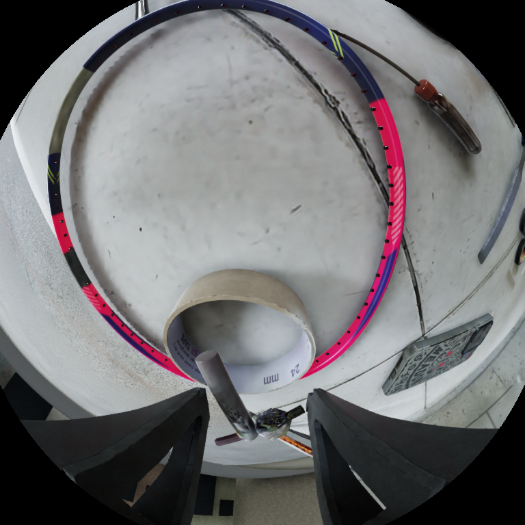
Query: Say how far the tool tip is from the masking tape roll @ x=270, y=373. Use cm.
Result: 6.1 cm
Query: How far forward, along the gripper's axis, is the grey phone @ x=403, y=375 from the tips of the jaws? Use cm.
Result: 6.5 cm
Query: Give the horizontal offset in the image from the fingertips to the grey phone. Use cm.
Result: right by 13.4 cm
